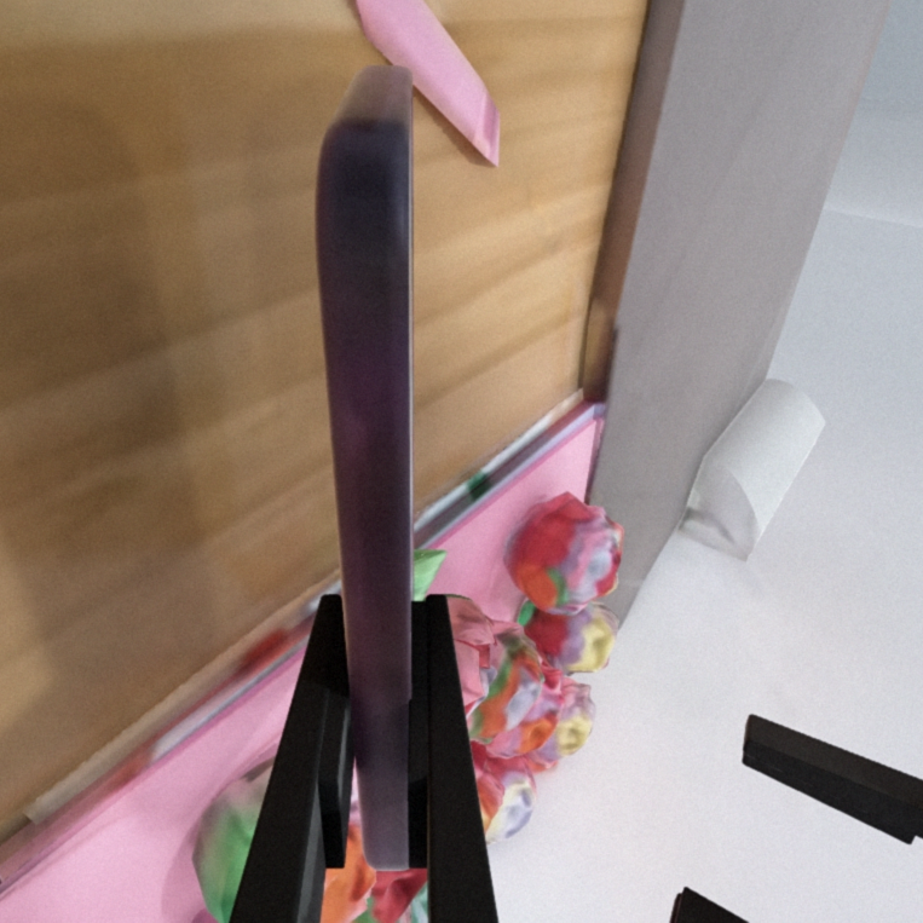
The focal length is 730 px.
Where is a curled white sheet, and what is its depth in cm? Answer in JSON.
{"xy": [767, 465], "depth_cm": 55.8}
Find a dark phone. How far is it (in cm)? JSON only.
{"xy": [378, 578], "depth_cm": 10.4}
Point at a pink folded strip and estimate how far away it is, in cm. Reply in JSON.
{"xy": [446, 69], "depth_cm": 19.1}
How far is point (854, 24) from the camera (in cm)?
45.7
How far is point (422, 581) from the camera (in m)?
0.243
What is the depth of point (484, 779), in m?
0.318
